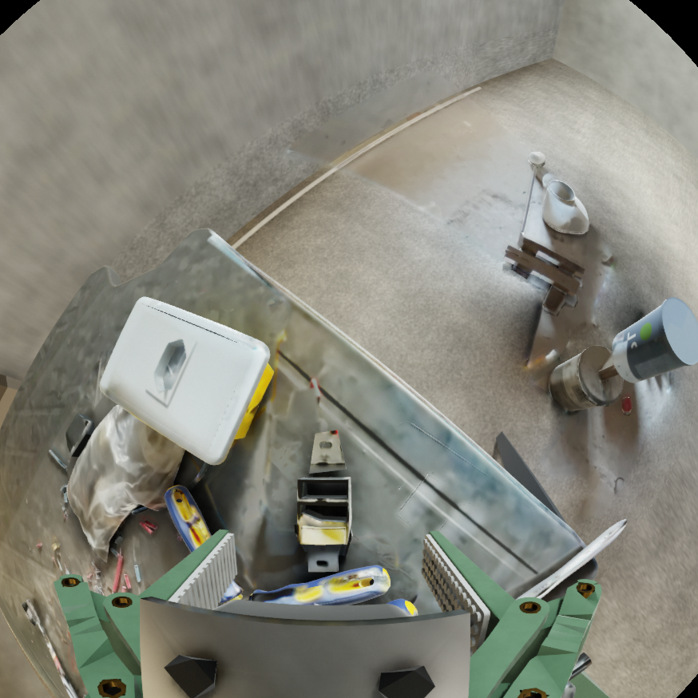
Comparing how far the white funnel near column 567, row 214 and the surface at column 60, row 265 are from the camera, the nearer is the surface at column 60, row 265.
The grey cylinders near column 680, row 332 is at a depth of 0.390 m.
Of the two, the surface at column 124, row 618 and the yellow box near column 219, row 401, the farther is the yellow box near column 219, row 401.
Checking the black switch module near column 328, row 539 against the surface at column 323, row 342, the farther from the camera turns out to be the surface at column 323, row 342.
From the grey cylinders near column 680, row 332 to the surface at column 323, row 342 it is 0.667 m.
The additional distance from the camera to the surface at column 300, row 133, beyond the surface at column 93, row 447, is 0.813 m.
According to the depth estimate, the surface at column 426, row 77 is 1.145 m from the camera.
